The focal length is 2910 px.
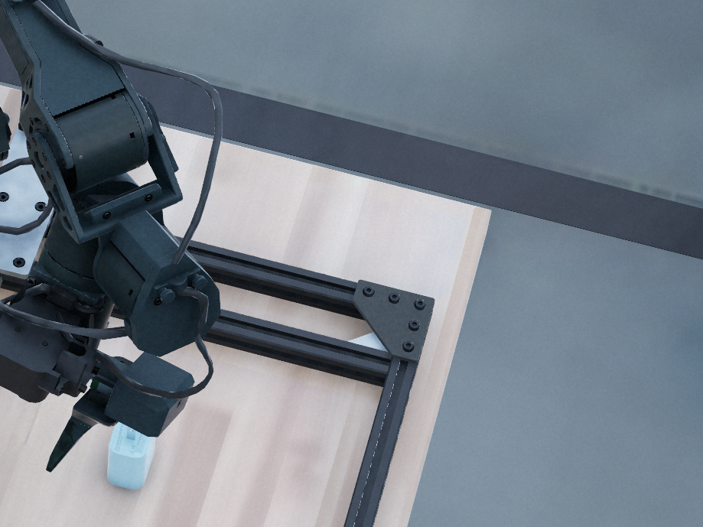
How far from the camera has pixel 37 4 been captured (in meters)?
1.83

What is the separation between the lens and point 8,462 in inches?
82.98

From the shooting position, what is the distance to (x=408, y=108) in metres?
3.33

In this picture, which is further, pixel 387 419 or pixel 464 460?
pixel 464 460

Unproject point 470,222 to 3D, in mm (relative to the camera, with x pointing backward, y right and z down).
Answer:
(-2278, 93, -32)

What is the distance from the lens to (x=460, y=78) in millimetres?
3359

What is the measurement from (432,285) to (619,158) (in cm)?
110.9

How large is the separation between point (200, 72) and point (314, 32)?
148 millimetres

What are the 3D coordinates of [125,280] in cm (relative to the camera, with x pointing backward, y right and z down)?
(-181.2, -14.0, 1.0)

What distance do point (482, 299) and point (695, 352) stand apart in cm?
23.9

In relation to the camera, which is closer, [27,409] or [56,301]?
[56,301]

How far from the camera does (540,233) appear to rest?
3.24 meters

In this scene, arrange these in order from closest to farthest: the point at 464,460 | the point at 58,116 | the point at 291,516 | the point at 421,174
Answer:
the point at 58,116 < the point at 291,516 < the point at 464,460 < the point at 421,174

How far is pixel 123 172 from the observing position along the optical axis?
6.020 feet

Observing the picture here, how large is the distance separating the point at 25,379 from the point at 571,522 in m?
1.27

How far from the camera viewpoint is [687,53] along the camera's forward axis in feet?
11.21

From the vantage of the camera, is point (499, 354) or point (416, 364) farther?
point (499, 354)

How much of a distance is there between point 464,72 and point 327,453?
1.29 meters

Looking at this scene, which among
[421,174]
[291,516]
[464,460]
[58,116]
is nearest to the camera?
[58,116]

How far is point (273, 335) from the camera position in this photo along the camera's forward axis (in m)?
2.18

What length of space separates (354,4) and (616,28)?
0.31 metres

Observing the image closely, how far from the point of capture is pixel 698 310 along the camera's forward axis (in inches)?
125.88

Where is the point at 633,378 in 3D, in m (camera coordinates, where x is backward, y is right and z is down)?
(-3.135, 0.304, 0.124)
